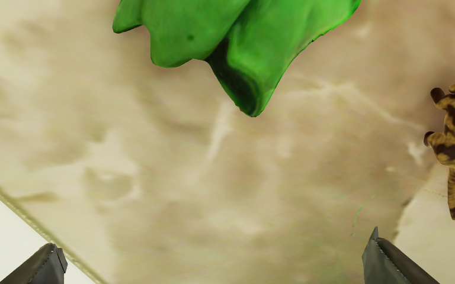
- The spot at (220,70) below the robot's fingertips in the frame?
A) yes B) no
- B)
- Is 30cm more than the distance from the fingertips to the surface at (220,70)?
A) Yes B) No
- A)
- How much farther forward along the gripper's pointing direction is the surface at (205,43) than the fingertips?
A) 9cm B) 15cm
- B)
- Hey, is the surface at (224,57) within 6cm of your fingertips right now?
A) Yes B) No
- B)
